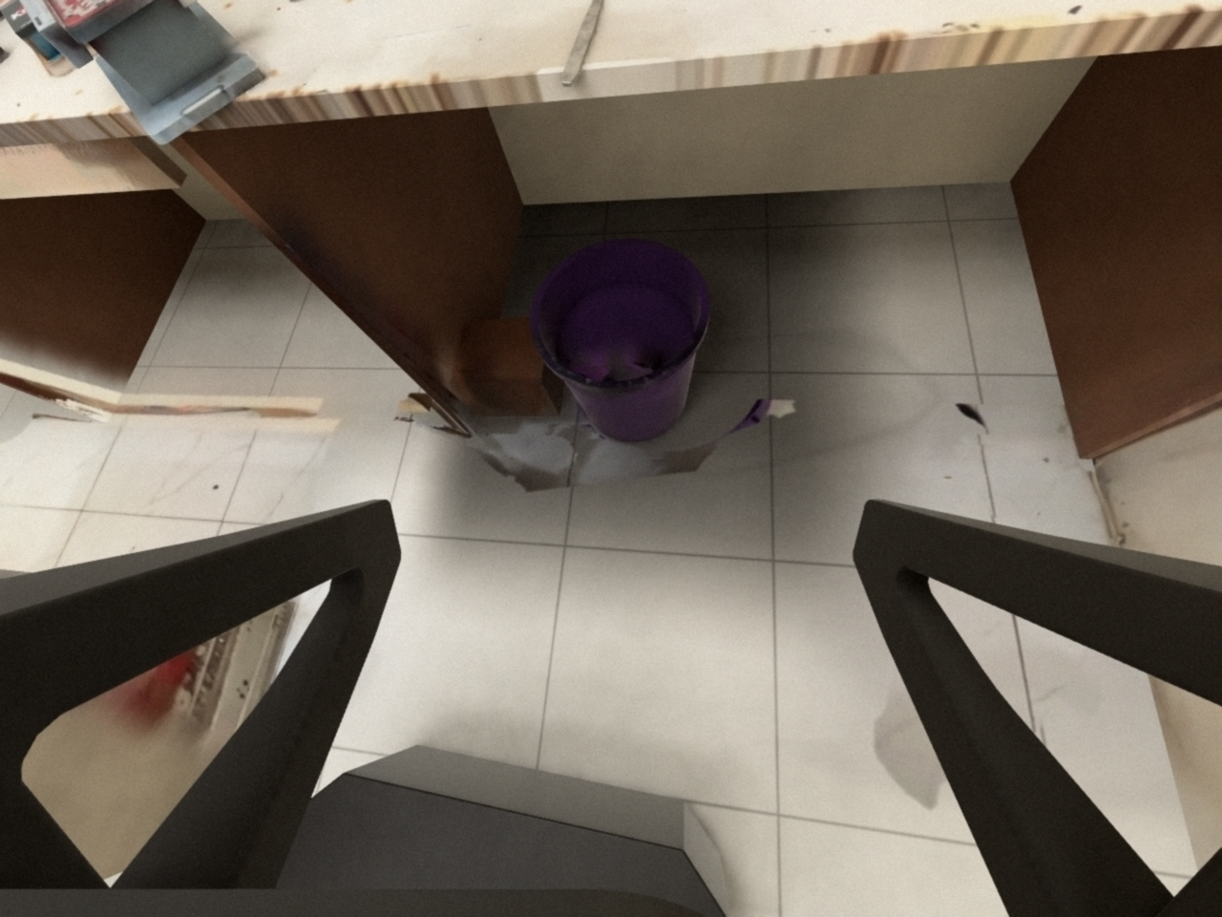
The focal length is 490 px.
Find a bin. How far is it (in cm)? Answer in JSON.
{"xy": [627, 309], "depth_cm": 94.5}
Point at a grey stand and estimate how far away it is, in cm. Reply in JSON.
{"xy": [149, 62], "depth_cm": 38.1}
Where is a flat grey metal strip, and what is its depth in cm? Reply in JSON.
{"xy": [579, 47], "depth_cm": 35.6}
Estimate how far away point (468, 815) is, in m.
0.656
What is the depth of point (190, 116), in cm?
39.1
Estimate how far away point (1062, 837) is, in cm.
6.2
